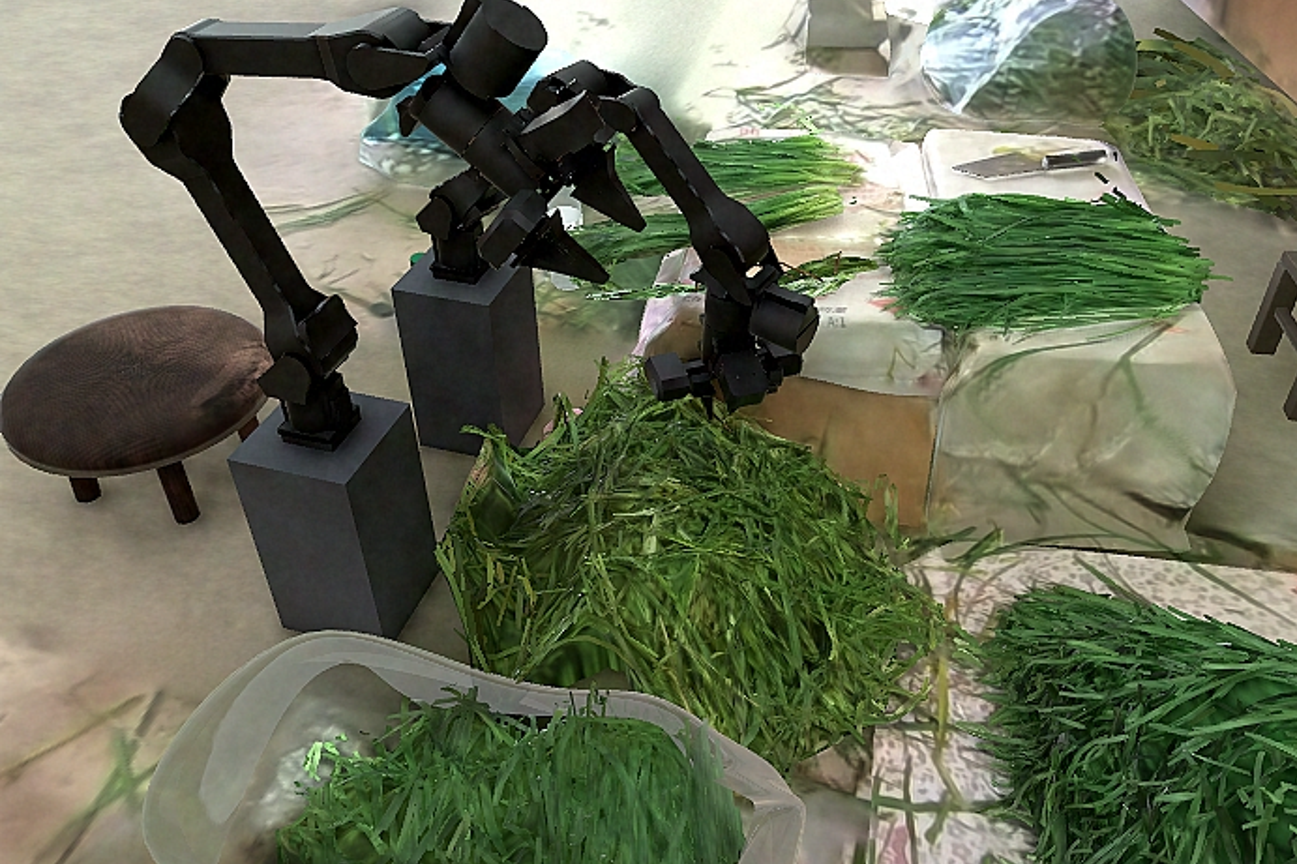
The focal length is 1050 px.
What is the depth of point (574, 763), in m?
1.074
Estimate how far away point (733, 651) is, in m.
1.181
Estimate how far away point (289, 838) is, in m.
1.065
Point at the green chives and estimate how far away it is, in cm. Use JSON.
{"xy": [482, 834], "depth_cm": 102.9}
